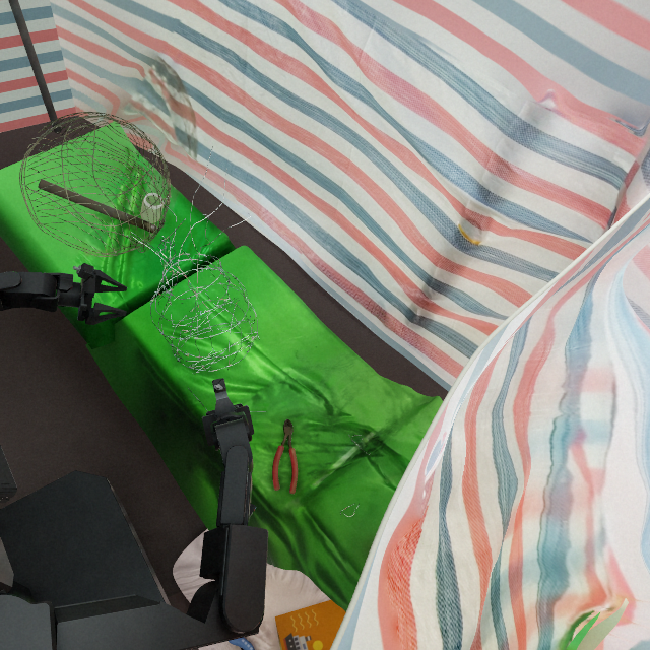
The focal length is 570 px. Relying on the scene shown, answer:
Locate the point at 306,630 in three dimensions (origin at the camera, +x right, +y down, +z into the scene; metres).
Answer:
(-0.052, 0.841, 1.570)

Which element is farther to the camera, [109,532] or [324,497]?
[109,532]

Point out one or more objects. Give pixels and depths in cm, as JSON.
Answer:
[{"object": "red handled pliers", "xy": [274, 468], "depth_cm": 132.6}]

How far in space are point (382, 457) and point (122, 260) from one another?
0.889m

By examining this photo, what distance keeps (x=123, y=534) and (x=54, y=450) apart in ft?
1.664

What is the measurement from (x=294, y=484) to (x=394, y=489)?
233mm

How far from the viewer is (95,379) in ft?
6.558

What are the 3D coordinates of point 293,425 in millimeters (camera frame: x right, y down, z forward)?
(-78, 245, 1394)

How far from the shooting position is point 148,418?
1572 mm

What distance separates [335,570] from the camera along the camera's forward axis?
1.268 meters

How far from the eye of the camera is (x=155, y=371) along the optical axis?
1.451 metres

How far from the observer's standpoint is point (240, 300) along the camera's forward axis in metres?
1.561

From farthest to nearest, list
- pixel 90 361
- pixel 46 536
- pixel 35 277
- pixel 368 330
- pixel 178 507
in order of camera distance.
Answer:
pixel 368 330 > pixel 90 361 > pixel 178 507 > pixel 46 536 > pixel 35 277

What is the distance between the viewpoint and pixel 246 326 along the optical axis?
4.976 ft

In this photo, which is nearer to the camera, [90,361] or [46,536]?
[46,536]

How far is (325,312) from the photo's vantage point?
2.261 m

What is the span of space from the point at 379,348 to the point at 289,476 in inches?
37.06

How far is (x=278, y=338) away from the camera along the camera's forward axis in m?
1.508
